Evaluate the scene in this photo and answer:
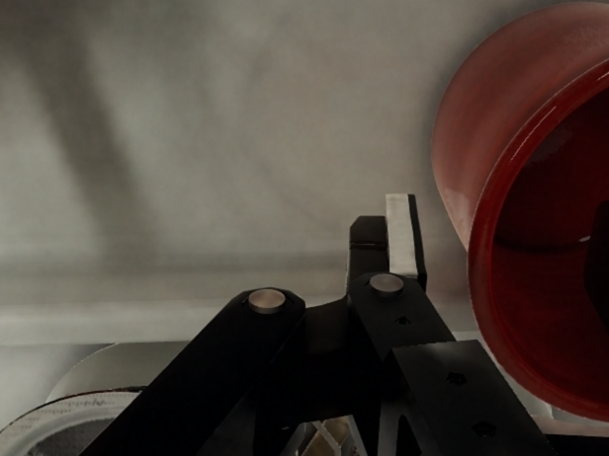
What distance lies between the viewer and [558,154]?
233mm

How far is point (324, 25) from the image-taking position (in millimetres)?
219

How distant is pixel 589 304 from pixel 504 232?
37mm

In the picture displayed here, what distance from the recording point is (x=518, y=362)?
17.3 cm

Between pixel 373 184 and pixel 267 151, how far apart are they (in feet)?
0.110

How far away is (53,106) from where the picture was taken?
0.740ft

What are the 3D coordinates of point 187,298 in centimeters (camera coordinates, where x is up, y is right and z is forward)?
(-2.0, -3.4, 22.9)

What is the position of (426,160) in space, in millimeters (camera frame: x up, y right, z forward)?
(20, 37, 237)

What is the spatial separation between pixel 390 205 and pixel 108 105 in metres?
0.106

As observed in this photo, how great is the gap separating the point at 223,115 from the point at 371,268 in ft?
0.340

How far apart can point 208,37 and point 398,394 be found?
0.147 metres

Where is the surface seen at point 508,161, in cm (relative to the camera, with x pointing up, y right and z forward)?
(1.3, 4.0, 15.3)

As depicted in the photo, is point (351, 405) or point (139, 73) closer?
point (351, 405)

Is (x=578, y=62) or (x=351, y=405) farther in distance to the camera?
(x=578, y=62)

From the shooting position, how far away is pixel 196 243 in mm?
245

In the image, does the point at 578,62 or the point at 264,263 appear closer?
the point at 578,62

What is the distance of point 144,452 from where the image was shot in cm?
9.1

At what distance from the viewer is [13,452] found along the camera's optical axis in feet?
0.759

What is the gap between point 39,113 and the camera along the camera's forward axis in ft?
0.742

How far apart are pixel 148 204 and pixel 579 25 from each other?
0.430 feet

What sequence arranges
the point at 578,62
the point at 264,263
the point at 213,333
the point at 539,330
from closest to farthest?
the point at 213,333 → the point at 578,62 → the point at 539,330 → the point at 264,263

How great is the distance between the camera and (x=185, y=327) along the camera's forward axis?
0.229 metres

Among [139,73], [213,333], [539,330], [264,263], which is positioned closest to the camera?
[213,333]
